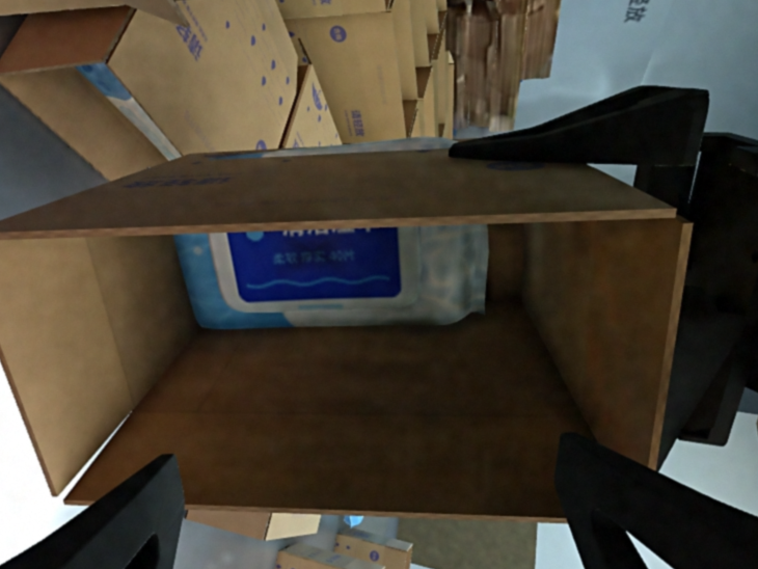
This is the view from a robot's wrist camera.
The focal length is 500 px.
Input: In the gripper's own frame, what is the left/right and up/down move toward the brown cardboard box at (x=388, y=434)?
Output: 0.012 m right, then 0.039 m down
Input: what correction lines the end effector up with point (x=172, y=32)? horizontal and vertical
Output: 0.096 m left, then 0.102 m up
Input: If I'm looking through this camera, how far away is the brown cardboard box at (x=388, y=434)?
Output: 0.174 m
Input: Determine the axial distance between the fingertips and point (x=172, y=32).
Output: 0.234 m
